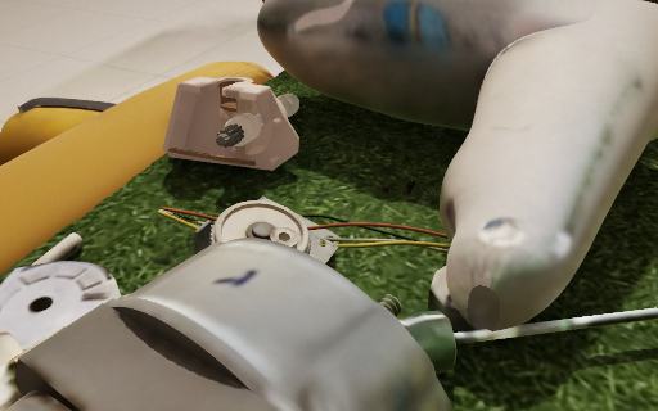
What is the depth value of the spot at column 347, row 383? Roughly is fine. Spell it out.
four inches
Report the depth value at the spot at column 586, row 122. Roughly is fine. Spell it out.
eight inches
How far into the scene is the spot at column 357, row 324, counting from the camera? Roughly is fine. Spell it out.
four inches
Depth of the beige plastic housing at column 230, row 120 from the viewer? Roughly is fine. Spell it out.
eleven inches
